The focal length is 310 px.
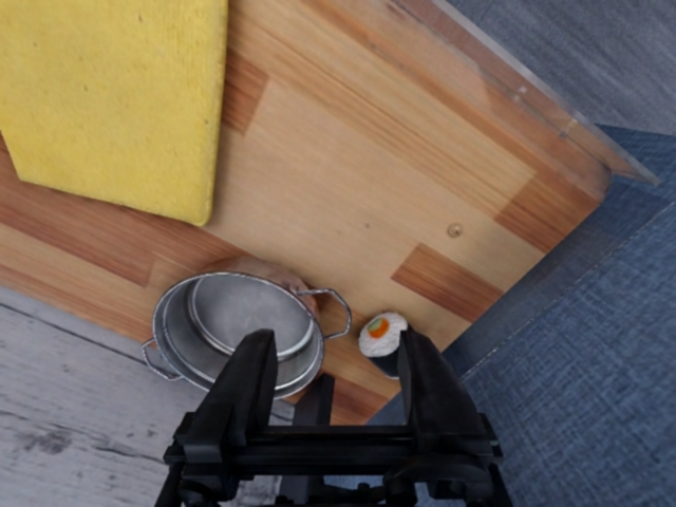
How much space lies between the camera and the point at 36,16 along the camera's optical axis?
0.126m

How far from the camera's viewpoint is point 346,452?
9.2 centimetres

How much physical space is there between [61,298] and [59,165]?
4.04 inches

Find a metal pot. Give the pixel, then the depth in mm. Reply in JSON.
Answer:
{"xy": [227, 289], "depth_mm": 197}

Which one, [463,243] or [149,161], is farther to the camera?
[463,243]

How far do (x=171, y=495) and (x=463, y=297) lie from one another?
0.558 ft

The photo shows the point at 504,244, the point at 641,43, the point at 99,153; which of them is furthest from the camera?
the point at 641,43

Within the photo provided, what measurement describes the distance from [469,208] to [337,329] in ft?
0.371

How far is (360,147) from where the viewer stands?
6.06 inches

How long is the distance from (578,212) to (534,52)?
657mm

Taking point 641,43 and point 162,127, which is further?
point 641,43

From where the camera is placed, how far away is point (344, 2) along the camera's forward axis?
0.417 feet

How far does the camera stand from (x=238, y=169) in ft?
0.531

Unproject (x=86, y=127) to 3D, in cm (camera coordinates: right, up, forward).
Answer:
(-11.9, 6.0, 14.6)

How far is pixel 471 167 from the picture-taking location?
156 mm

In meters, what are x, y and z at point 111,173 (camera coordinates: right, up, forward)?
(-0.115, 0.040, 0.157)

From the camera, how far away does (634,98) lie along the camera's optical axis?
0.656 m

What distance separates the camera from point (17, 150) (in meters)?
0.153
